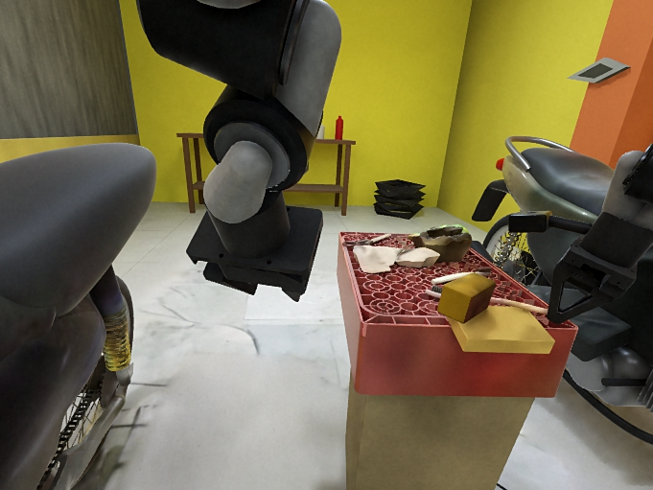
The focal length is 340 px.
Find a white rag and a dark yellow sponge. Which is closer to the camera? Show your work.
White rag: pixel (413, 256), depth: about 67.2 cm
Dark yellow sponge: pixel (462, 299), depth: about 42.4 cm
Compare the depths: 42.4 < 67.2
Closer to the camera: dark yellow sponge
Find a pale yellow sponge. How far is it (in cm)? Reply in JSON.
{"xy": [507, 336], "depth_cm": 41.8}
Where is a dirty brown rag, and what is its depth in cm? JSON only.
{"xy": [456, 242], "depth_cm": 67.4}
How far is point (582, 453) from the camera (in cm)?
104.0
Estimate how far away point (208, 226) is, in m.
0.291
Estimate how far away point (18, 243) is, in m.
0.421
